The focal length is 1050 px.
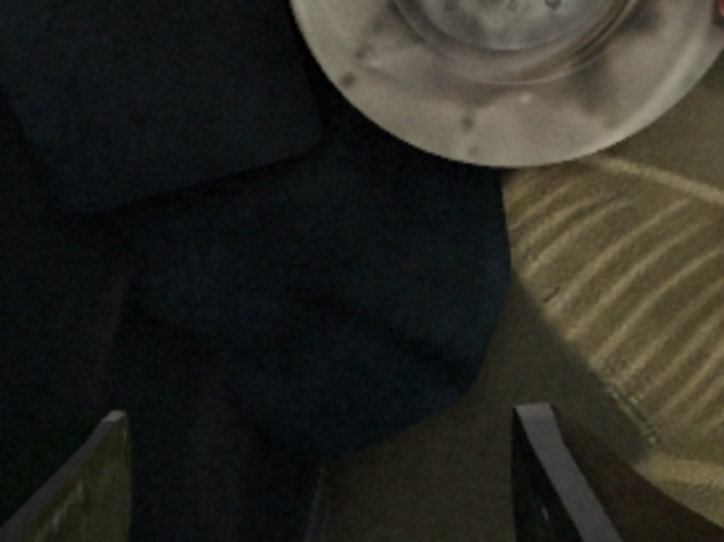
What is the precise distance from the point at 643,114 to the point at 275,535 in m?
0.18

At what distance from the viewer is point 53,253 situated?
29.8 cm

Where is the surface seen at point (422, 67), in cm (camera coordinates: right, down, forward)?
(1.9, -6.3, 32.0)

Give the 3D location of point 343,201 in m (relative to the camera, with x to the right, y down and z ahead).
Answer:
(-0.006, -0.024, 0.362)

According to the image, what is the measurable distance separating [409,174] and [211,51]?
8.3 centimetres

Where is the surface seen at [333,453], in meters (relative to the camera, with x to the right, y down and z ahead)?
(-0.011, 0.069, 0.404)

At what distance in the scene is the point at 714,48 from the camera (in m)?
0.31

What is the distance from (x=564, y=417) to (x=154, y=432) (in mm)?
207

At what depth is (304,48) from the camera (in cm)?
34.9

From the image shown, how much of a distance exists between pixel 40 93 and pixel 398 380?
169mm

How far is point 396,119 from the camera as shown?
0.33m

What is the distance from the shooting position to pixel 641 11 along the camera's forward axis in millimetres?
310

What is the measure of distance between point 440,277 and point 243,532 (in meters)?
0.11

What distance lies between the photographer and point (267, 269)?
363 mm

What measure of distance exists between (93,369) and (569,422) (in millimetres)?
201

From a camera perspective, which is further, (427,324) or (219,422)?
(427,324)

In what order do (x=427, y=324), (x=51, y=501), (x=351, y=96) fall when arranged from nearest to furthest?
(x=51, y=501) < (x=351, y=96) < (x=427, y=324)

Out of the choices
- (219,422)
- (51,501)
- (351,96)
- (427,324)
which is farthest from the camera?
(427,324)

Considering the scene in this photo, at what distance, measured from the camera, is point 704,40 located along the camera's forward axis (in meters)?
0.31

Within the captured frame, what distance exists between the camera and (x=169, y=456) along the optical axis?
0.30 metres

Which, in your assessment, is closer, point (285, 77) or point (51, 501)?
point (51, 501)

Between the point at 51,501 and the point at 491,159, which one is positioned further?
the point at 491,159

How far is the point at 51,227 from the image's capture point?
1.001 feet
